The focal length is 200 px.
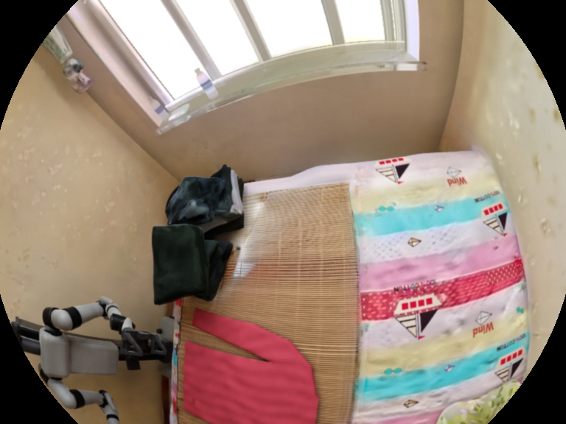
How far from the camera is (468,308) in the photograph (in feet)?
1.396

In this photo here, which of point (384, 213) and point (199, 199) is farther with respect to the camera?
point (199, 199)

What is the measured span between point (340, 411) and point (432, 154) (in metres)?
1.088

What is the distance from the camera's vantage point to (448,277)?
502mm

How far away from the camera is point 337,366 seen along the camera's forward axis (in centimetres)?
50.8

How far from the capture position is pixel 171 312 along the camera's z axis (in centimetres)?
135.8

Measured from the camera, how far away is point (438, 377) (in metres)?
0.366

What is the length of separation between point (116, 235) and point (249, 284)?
1.024 meters

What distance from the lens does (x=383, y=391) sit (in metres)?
0.419

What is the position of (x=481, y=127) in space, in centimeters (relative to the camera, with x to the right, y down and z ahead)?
(95.1, -40.4, 57.5)

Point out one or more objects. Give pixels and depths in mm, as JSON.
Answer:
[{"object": "pinkish-red garment", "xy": [230, 378], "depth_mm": 569}, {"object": "dark folded clothing", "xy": [226, 193], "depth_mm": 810}, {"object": "bamboo mat", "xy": [267, 280], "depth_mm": 735}, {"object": "folded black clothing", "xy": [213, 292], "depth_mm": 740}, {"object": "dark green folded garment", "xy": [172, 246], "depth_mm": 687}]

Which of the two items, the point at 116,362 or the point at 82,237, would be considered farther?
the point at 82,237

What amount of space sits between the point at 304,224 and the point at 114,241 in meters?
1.225

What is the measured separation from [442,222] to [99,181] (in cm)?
181.9

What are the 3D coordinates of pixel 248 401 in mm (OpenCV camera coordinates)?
(-126, 696, 506)

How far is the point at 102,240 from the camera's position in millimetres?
920

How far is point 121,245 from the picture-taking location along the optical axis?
105.5 centimetres
